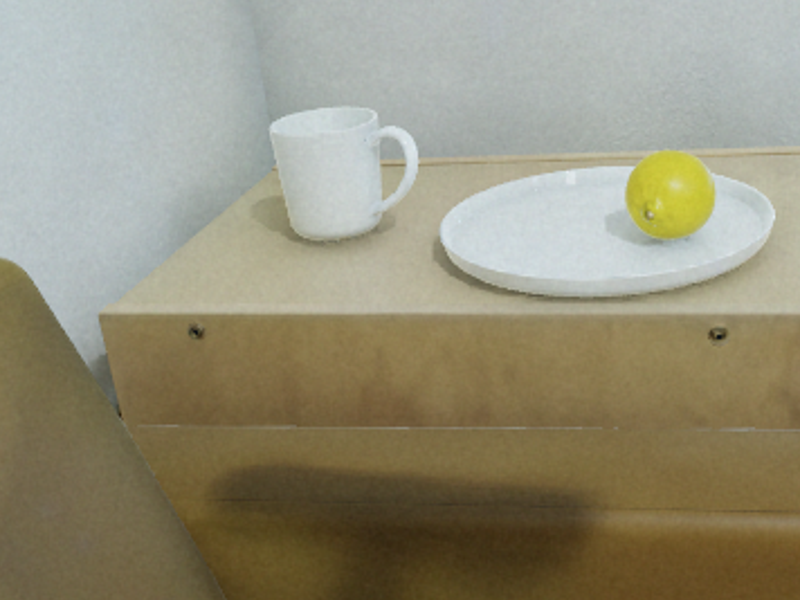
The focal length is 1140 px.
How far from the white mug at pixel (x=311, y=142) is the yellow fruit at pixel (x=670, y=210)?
292 mm
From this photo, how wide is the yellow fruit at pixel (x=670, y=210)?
69 mm
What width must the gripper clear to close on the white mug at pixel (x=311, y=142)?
120 mm
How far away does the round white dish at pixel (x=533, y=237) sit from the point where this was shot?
920 mm
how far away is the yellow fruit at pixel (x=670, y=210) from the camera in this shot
851 mm
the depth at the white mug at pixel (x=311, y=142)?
919 mm
